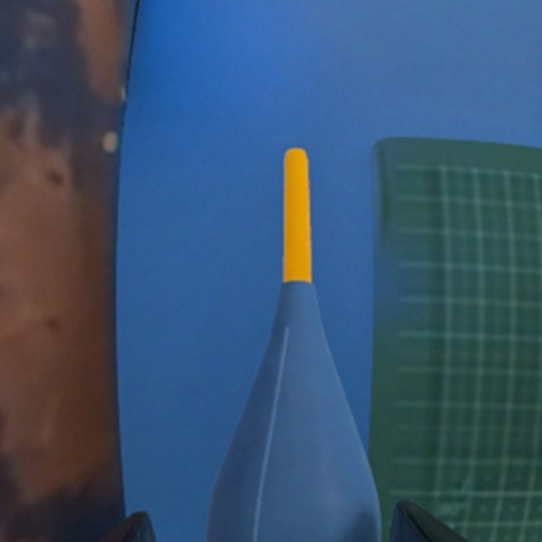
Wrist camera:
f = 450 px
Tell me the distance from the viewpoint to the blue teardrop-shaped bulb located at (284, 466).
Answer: I'd estimate 0.091 m.
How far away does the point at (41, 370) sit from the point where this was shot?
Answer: It's about 0.097 m away.
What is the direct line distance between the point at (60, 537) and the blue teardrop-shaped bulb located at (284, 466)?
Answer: roughly 0.063 m
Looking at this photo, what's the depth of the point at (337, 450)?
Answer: 0.095 m or so.
